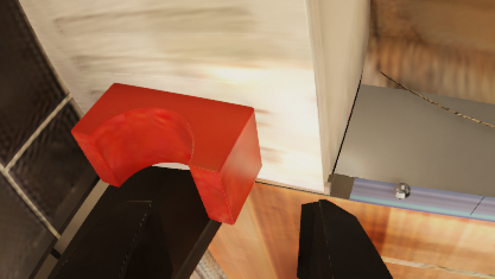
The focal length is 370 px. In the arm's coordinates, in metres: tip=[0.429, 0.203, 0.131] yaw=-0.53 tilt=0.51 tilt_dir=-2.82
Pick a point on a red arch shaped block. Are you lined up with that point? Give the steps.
Red arch shaped block: at (112, 138)
Where the gripper would land: (291, 116)
Offset right in the image ≈ -0.060 m
Offset up in the image ≈ -0.011 m
Image right, in the arm's axes = (cos(yaw), sin(yaw)) = (cos(-0.53), sin(-0.53)) = (0.863, -0.506)
Image up, in the arm's axes = (-sin(yaw), cos(yaw)) = (0.506, 0.863)
Move = offset right × image right + offset up × image up = -0.060 × (0.863, -0.506) + (-0.011) × (0.506, 0.863) = (-0.057, 0.021) m
Target = tip + move = (0.429, 0.203) + (-0.057, 0.021) = (0.372, 0.224) m
Distance to move = √((-0.057)² + 0.021²) = 0.061 m
Lined up (within 0.02 m)? 0.061 ≥ 0.02, so no
